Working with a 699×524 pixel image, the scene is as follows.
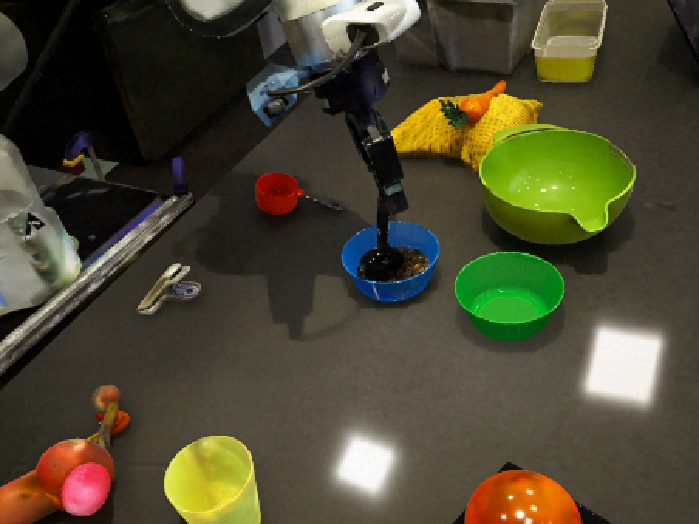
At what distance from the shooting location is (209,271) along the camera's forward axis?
972 millimetres

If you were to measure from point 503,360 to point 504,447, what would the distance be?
0.113 m

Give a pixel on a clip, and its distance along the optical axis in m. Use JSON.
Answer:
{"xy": [184, 294], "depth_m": 0.923}

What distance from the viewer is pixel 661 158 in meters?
1.033

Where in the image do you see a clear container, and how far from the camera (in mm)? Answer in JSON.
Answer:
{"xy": [554, 39], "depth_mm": 1382}

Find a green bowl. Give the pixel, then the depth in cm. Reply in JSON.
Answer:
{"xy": [543, 176], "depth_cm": 98.9}

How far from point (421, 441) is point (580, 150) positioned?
47.4cm

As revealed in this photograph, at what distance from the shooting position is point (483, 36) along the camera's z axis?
49.50 inches

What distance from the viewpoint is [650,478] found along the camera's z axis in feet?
2.131

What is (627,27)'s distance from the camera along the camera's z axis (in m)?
1.385

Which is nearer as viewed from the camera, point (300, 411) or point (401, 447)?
point (401, 447)

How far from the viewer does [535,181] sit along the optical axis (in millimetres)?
989

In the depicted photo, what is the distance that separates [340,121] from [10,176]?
53.8cm

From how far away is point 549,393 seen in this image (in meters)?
0.738

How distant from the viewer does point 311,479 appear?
0.696 metres

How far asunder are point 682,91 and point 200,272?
32.22 inches

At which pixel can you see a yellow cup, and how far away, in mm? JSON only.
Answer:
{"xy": [194, 484], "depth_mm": 658}

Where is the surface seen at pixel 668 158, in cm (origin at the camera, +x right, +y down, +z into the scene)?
(45.5, -14.8, 103.1)

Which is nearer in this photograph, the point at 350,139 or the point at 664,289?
the point at 664,289

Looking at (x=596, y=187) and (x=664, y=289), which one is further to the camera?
(x=596, y=187)

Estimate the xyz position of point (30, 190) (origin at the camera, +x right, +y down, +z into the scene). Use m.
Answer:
(-0.445, -0.099, 1.004)

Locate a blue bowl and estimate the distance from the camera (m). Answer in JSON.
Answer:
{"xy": [390, 289], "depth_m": 0.845}
